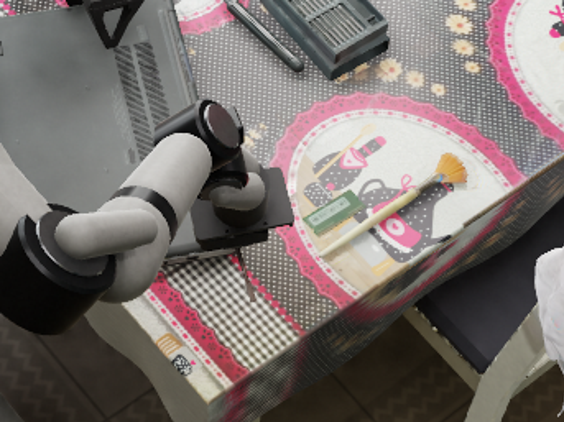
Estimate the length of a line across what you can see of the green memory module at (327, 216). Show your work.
True size ≈ 6.8 cm
Opposite edges: (310, 228), (358, 197)
Size in the image = √((358 − 310)² + (228 − 197)²) = 57 px
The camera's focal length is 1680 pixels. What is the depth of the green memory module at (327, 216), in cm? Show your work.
Depth = focal length × true size / size in the image = 1680 × 6.8 / 57 = 200.4 cm
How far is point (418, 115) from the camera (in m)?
1.997
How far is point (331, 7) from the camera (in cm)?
200.5
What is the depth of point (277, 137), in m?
1.955
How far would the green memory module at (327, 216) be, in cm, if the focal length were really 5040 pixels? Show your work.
Depth = focal length × true size / size in the image = 5040 × 6.8 / 57 = 601.3 cm
